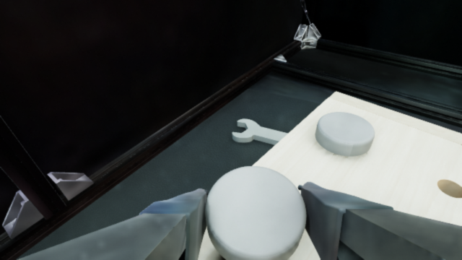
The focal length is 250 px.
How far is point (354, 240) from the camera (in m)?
0.061
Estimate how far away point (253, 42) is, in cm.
47.6
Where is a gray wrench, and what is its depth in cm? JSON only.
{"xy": [264, 135], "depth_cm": 35.2}
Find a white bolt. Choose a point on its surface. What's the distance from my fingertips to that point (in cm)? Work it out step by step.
Where the fingertips would meet: at (252, 193), depth ≈ 9.5 cm
White bolt: at (260, 197), depth ≈ 8.5 cm
Forward = object depth − fingertip depth = 8.5 − 9.5 = -1.0 cm
Right of the fingertips ≈ 0.2 cm
Down from the fingertips ≈ -0.1 cm
Total distance = √(forward² + right² + down²) = √((-1.0)² + 0.2² + (-0.1)²) = 1.0 cm
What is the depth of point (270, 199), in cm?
8.5
